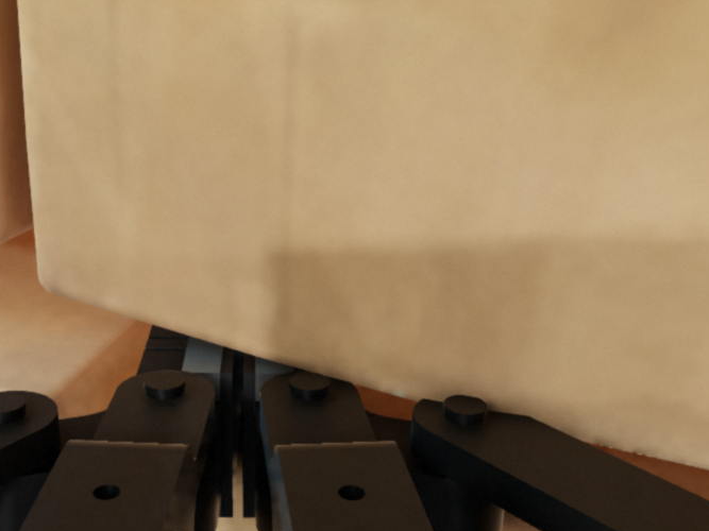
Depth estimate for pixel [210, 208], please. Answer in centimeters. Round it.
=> Close to 11 cm.
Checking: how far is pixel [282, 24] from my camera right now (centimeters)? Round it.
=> Looks like 10 cm.
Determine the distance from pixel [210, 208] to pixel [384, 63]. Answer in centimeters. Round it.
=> Roughly 3 cm.
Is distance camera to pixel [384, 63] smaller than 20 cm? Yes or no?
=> yes
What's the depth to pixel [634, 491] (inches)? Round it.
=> I'd estimate 4 in.
